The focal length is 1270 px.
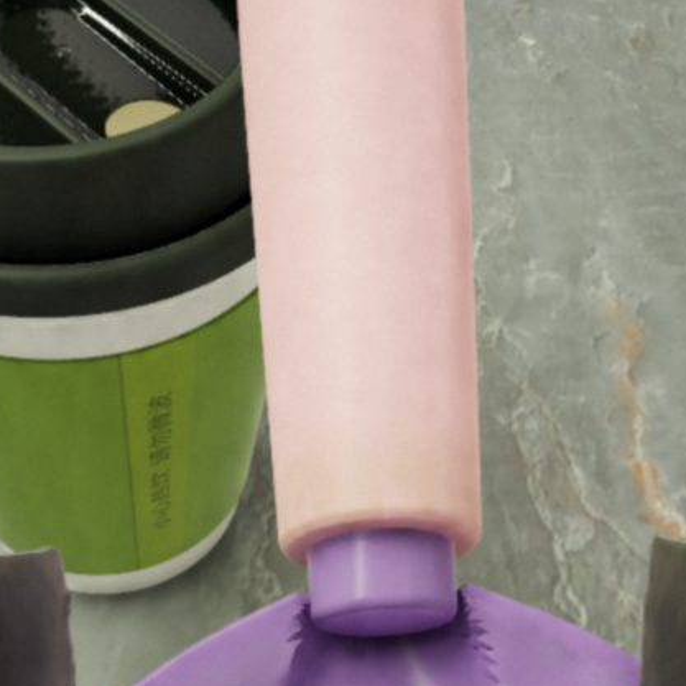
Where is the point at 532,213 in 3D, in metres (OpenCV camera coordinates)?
(0.056, -0.038, 0.371)

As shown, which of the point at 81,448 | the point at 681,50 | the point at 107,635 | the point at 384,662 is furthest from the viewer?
the point at 681,50

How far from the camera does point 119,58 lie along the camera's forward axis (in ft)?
0.688

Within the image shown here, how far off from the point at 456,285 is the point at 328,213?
0.53 inches

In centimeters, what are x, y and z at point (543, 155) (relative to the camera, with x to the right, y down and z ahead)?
(6.2, -5.8, 38.8)

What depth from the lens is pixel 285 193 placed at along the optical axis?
11.8 centimetres

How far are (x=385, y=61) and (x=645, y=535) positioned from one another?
0.678ft

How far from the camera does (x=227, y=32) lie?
21.4 cm

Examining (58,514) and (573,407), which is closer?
(58,514)

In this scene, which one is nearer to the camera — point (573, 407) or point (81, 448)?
point (81, 448)

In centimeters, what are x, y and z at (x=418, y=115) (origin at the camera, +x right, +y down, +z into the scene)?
(0.7, -2.1, 11.9)

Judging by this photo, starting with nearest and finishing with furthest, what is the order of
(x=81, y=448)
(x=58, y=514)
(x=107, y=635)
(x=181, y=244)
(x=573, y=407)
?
(x=181, y=244), (x=81, y=448), (x=58, y=514), (x=107, y=635), (x=573, y=407)

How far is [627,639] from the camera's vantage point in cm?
28.4

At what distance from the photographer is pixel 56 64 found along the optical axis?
20.7cm

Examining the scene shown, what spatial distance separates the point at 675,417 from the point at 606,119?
118mm

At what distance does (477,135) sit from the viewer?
0.392 m

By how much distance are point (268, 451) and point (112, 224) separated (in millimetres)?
130

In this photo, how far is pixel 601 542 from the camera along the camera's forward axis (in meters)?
0.300

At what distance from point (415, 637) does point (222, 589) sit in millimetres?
180

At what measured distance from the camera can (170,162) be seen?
0.189m

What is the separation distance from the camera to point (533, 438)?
31.8 centimetres

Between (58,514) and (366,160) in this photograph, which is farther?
(58,514)

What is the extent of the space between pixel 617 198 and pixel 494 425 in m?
0.096
